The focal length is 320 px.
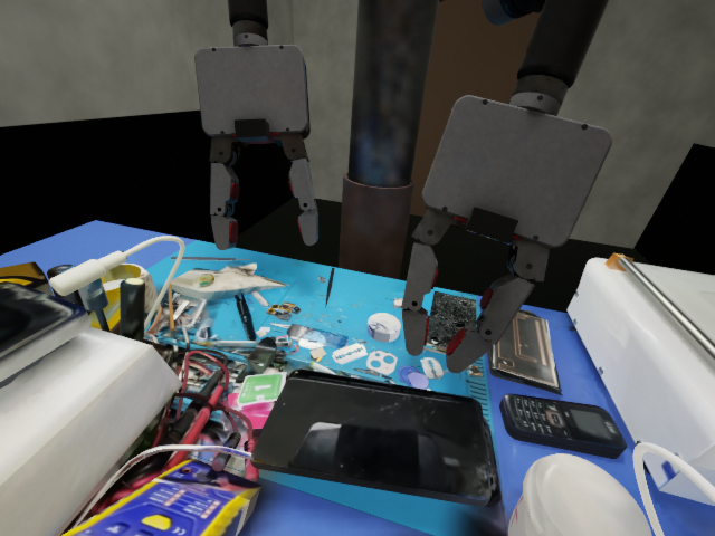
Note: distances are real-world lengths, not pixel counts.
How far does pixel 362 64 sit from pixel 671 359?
1.914 ft

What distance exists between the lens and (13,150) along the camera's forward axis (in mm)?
1006

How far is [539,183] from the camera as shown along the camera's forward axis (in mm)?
301

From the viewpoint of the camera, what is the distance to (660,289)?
365 millimetres

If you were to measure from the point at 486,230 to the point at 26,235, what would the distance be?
146.4cm

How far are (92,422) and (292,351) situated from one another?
21.6 centimetres

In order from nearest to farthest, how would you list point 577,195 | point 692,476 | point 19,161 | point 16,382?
point 692,476, point 16,382, point 577,195, point 19,161

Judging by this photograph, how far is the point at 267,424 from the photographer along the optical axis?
0.276m

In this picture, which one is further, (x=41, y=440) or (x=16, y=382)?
(x=16, y=382)

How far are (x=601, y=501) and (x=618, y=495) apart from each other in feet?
0.052

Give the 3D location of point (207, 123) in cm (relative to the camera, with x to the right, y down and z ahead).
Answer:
(-20.6, -19.8, 43.9)

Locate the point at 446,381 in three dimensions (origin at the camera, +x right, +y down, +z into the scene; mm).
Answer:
(106, 136, 383)

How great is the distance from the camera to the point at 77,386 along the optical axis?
0.214m

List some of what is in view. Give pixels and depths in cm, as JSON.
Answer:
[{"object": "black keypad mobile phone", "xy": [540, 419], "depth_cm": 33.1}, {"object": "white cloth rag", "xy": [229, 278], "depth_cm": 49.9}, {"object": "repair mat", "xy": [341, 314], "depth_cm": 47.8}]

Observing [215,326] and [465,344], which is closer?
[465,344]

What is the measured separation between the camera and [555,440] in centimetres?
31.6

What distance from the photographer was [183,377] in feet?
1.165

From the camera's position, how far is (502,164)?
307 millimetres
